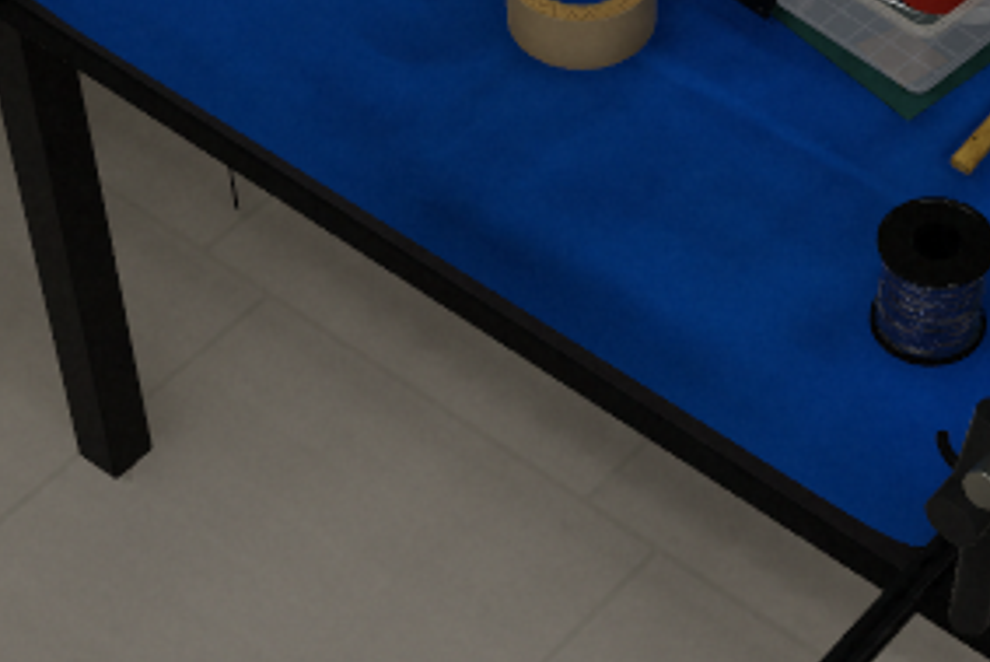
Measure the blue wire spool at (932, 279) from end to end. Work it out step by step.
True span ≈ 11.7 cm
Edge pixels: (923, 367), (942, 196)
Span in pixels = √((942 − 923)² + (367 − 196)²) = 172 px
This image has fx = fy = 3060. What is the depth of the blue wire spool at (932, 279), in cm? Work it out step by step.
Distance from the camera = focal length × true span / span in pixels = 3060 × 11.7 / 172 = 208.2 cm
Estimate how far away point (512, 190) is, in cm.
217.1
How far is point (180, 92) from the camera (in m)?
2.218
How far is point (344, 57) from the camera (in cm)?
224.7
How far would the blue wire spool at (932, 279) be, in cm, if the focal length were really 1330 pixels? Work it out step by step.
Distance from the camera = focal length × true span / span in pixels = 1330 × 11.7 / 172 = 90.5 cm
